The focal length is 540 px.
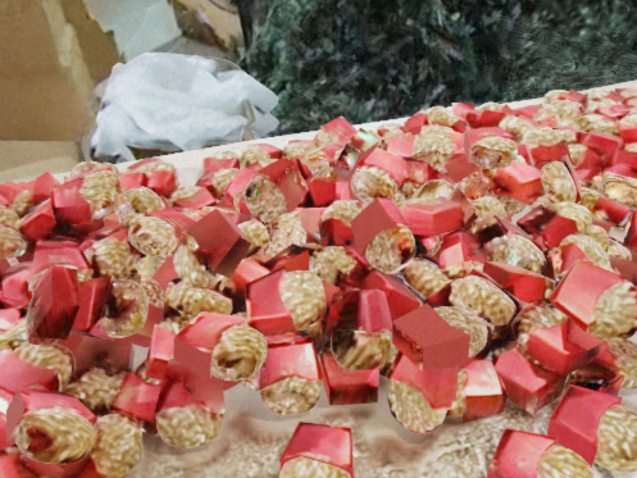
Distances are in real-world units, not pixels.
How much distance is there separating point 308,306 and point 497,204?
1.266ft

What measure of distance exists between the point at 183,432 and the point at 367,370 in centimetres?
21.2

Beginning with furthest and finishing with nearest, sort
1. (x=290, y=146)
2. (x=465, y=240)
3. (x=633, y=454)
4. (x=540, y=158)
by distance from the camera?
(x=290, y=146), (x=540, y=158), (x=465, y=240), (x=633, y=454)

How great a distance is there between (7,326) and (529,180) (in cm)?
76.5

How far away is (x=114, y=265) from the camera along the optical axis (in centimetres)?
74.2

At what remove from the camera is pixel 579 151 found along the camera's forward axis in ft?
3.13

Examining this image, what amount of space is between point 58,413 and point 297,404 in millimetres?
245

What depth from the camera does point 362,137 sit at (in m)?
0.82

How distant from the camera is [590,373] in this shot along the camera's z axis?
61.0cm

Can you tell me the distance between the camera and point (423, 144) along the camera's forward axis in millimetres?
867

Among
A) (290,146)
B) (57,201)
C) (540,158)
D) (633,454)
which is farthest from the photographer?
(290,146)

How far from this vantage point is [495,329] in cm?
65.9

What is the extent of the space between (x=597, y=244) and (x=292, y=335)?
0.42m

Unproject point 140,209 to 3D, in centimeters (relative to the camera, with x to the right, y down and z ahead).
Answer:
(-27.1, -4.5, 81.7)

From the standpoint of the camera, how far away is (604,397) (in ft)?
1.88

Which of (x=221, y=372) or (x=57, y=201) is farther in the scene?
(x=57, y=201)

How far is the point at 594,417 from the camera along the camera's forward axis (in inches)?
21.84

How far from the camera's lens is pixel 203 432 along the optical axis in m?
0.57

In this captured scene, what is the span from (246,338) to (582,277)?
37.5 cm

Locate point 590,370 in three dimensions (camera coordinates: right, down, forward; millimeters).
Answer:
(310, 151, 609)

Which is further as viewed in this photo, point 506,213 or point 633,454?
point 506,213

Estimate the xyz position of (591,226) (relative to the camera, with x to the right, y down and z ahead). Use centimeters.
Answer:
(39.2, -1.8, 76.6)
